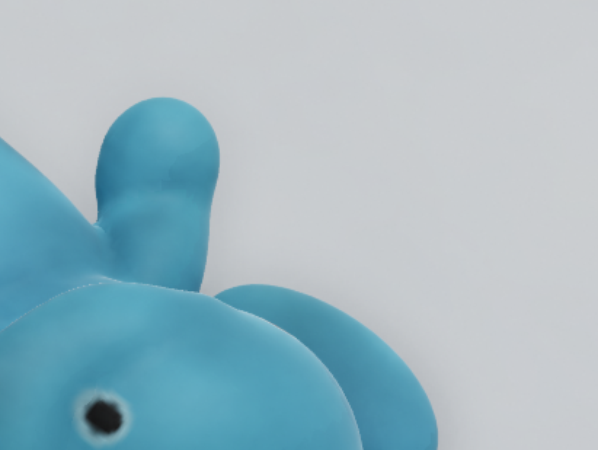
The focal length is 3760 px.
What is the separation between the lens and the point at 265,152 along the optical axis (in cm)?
45.3

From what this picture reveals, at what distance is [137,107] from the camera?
0.417 meters

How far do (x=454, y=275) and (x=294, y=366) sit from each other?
63 mm

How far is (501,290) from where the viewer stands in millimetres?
441

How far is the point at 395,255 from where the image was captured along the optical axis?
44.3 centimetres

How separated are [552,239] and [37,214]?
7.4cm

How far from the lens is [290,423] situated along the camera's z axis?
14.80 inches

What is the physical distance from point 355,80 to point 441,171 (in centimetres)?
1.8

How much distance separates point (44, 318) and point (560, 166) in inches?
4.03

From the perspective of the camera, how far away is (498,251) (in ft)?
1.461

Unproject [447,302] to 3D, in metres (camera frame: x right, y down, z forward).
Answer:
(0.017, 0.009, 0.438)

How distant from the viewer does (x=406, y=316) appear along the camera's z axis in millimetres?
435

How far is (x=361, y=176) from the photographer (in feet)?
1.484

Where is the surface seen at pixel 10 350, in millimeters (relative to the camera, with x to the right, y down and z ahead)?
(-29, 12, 372)

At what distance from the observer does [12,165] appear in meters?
0.409

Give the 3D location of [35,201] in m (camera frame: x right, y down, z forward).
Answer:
(-0.028, -0.003, 0.405)
